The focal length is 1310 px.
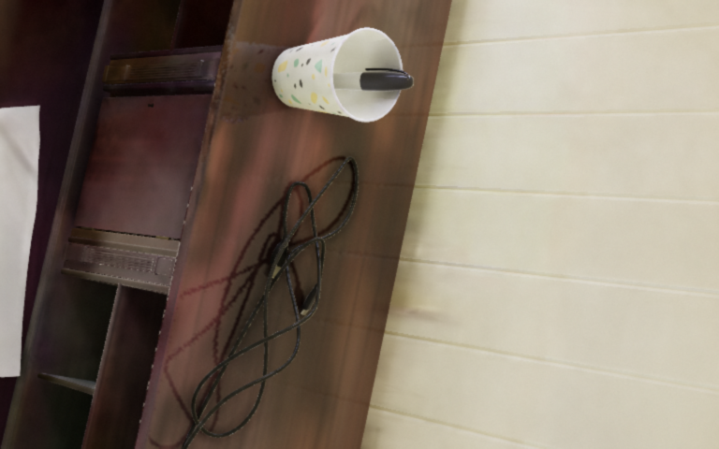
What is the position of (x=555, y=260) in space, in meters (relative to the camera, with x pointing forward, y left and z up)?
(1.297, -0.194, -0.036)

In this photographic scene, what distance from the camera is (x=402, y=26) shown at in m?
1.413

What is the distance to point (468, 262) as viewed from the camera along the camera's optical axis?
1385mm

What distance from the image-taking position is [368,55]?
1.287 meters

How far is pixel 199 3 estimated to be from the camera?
4.548 ft

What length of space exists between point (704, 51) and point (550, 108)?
182 millimetres

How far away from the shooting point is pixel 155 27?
1.502m

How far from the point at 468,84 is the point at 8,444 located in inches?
24.97

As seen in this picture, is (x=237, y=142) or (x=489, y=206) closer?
(x=237, y=142)

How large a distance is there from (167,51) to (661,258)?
21.70 inches

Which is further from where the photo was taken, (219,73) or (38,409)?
(38,409)

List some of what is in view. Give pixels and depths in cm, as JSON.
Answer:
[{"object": "black cable", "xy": [277, 260], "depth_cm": 128.3}]

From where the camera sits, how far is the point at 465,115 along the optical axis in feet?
4.723

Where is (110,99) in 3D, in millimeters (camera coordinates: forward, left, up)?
(1449, 275, 138)

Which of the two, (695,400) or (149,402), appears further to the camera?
(149,402)

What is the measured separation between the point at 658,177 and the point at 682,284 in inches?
4.29

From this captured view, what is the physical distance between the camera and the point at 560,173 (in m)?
1.318

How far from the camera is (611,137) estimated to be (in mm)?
1279
